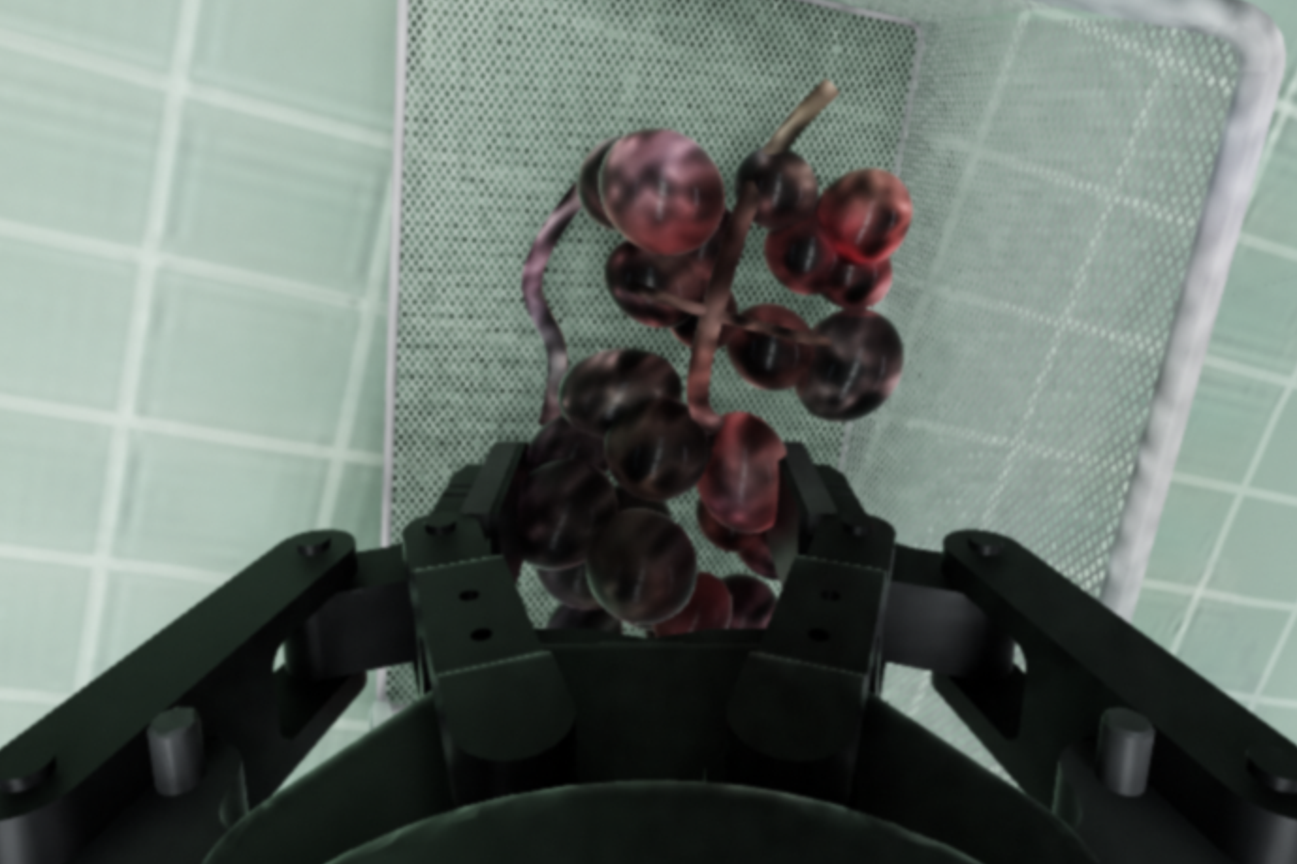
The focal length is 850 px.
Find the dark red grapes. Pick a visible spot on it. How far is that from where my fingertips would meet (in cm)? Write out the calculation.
Where the fingertips would meet: at (648, 492), depth ≈ 17.7 cm
Dark red grapes: at (618, 550), depth ≈ 15.8 cm
Ahead = object depth − fingertip depth = 15.8 − 17.7 = -1.9 cm
Right of the fingertips ≈ -0.6 cm
Down from the fingertips ≈ 0.7 cm
Total distance = √(ahead² + right² + down²) = √((-1.9)² + (-0.6)² + 0.7²) = 2.1 cm
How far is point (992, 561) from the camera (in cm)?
12.5
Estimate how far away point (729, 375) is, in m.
0.227
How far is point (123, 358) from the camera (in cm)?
19.4
